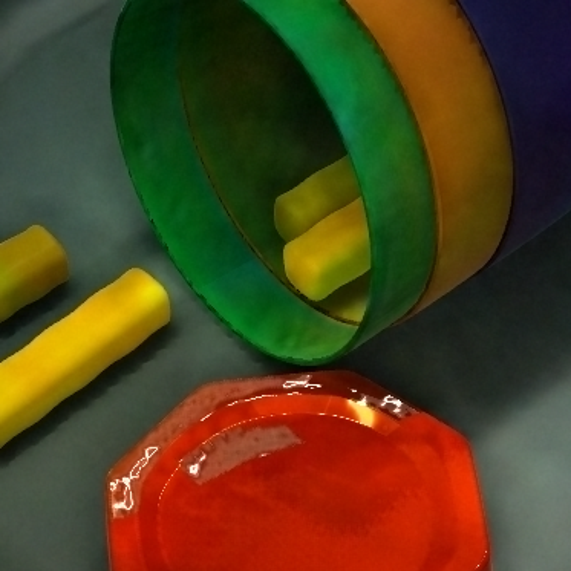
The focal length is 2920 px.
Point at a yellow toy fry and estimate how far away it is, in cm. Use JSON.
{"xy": [114, 334], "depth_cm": 54.8}
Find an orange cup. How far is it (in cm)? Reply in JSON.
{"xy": [466, 103], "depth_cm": 51.4}
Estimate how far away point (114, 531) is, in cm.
50.9
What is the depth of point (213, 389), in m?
0.532
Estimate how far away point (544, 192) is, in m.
0.533
